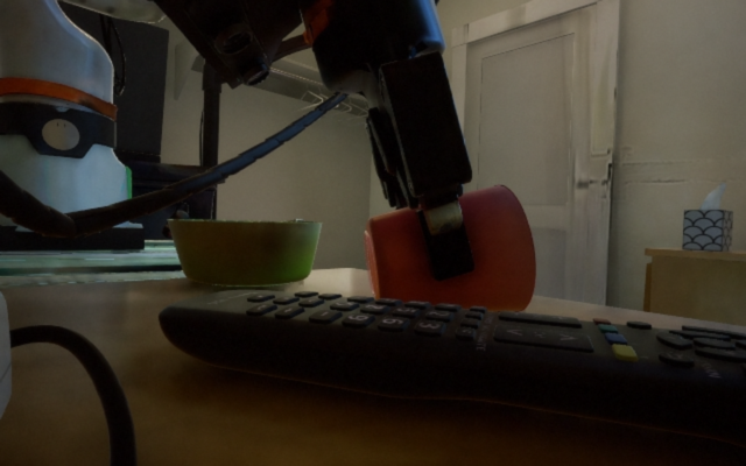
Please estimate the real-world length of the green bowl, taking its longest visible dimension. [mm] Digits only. 99
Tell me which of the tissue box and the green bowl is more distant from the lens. tissue box
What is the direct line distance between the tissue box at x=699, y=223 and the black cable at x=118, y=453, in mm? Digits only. 1664
